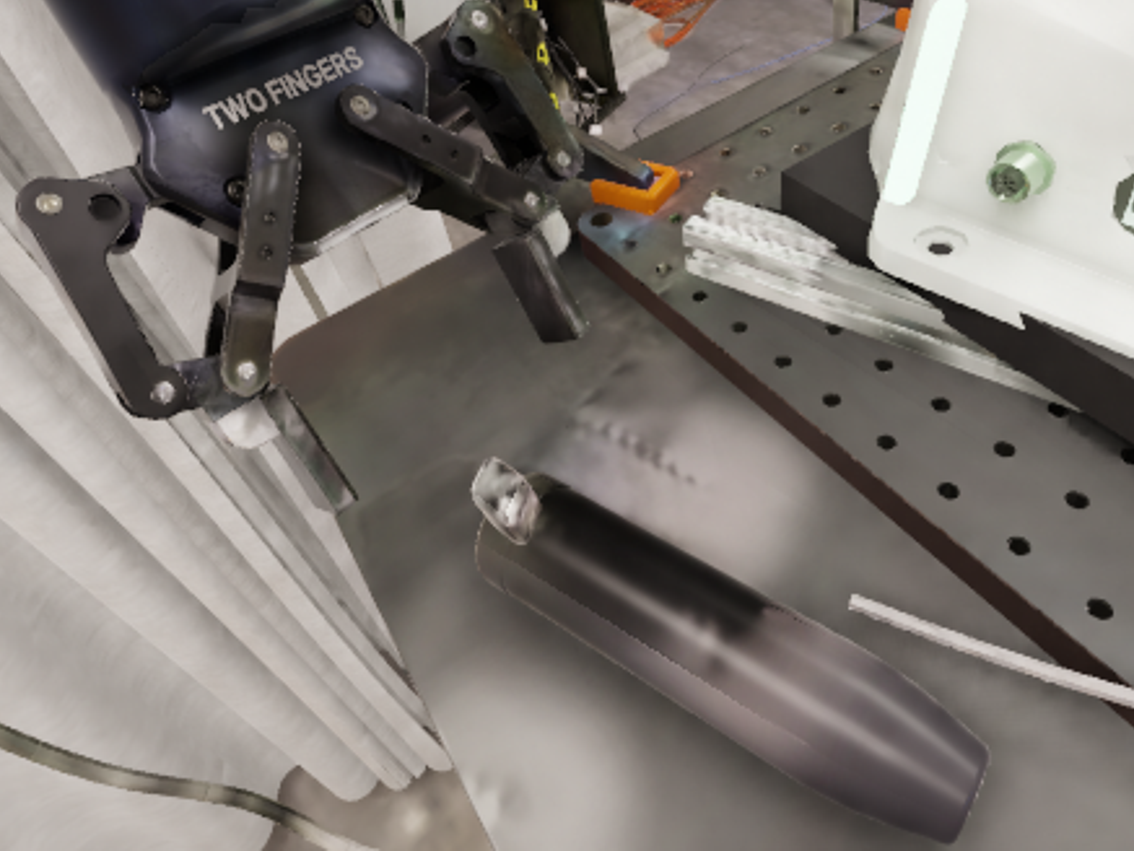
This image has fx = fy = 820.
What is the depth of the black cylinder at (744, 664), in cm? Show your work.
Real span ~ 14.5 cm
Edge pixels: (474, 502), (973, 801)
Span in pixels = sqrt((973 - 474)**2 + (801 - 502)**2) = 582 px
Distance from the camera = focal length * real span / span in pixels = 820 * 14.5 / 582 = 20.4 cm
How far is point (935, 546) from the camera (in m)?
0.26
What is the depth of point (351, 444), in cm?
35.0
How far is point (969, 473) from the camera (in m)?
0.27
